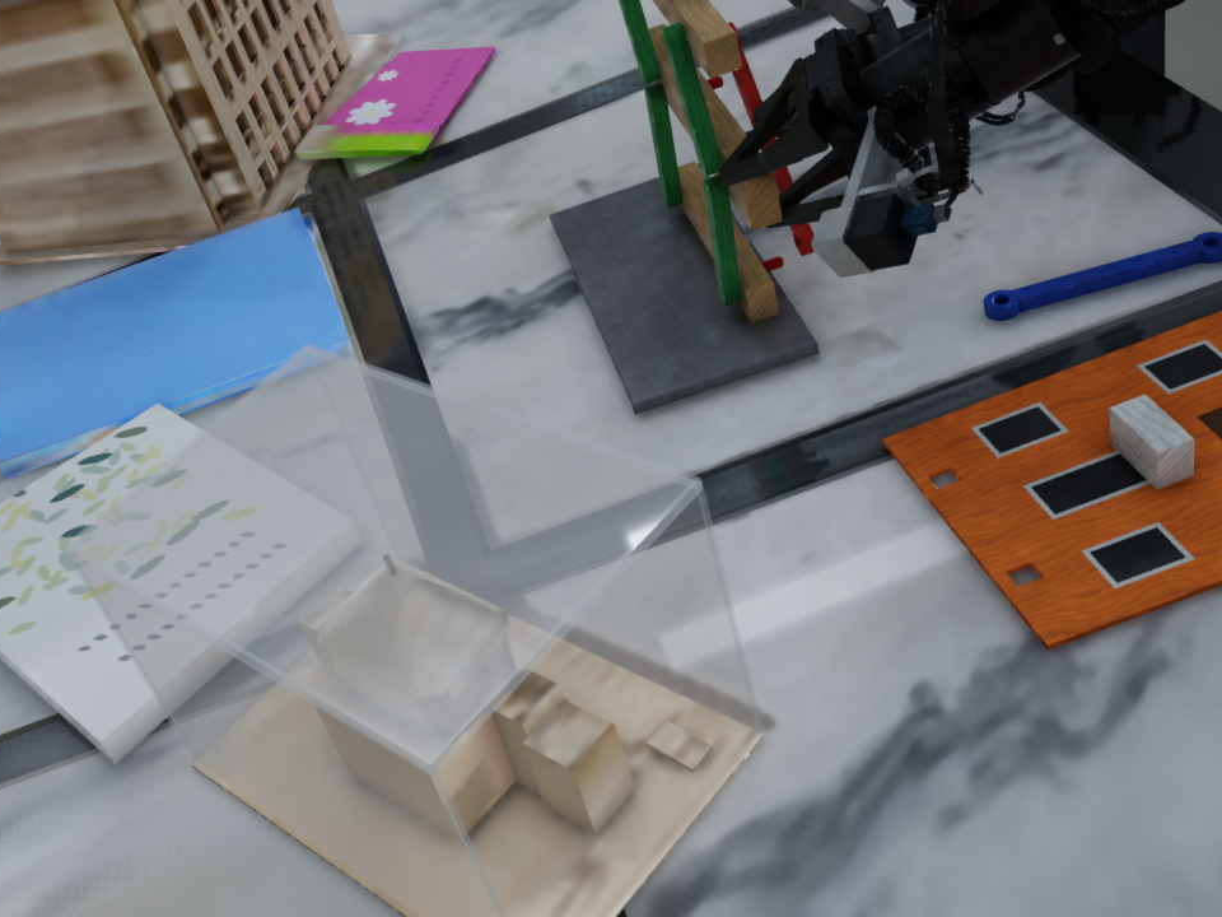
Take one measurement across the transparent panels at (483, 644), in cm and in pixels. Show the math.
Physical size ≈ 32.9 cm
Edge pixels: (188, 441), (707, 798)
Size in the image = √((707 − 188)² + (798 − 441)²) = 630 px
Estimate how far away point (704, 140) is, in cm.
93.3
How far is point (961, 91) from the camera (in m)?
0.827
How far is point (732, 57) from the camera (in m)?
0.886
